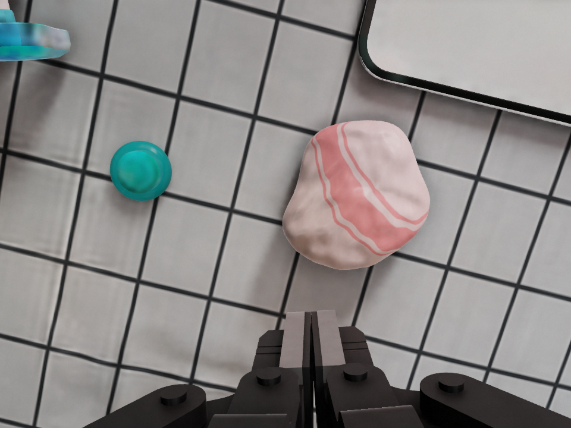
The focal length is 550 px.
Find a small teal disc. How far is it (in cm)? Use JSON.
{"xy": [131, 171], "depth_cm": 26.2}
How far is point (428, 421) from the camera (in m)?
0.104
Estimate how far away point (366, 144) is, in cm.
25.3
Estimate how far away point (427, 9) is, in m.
0.254
